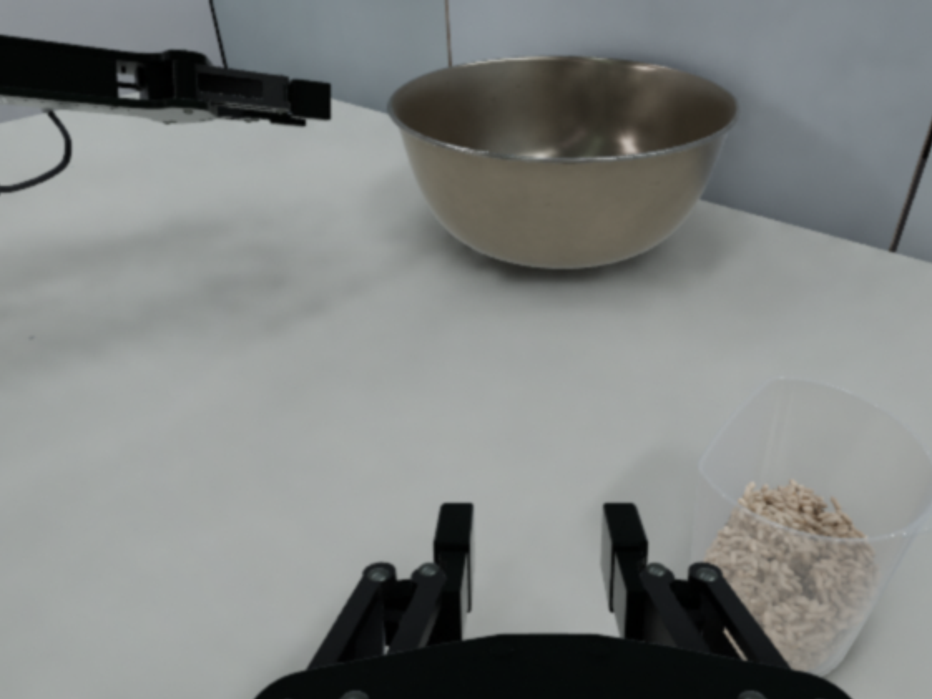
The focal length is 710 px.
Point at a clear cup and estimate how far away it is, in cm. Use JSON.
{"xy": [856, 452], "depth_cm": 23.5}
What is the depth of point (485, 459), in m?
0.31
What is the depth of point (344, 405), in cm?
34.4
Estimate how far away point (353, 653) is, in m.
0.13
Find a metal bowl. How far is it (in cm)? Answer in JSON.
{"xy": [608, 133], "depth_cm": 54.4}
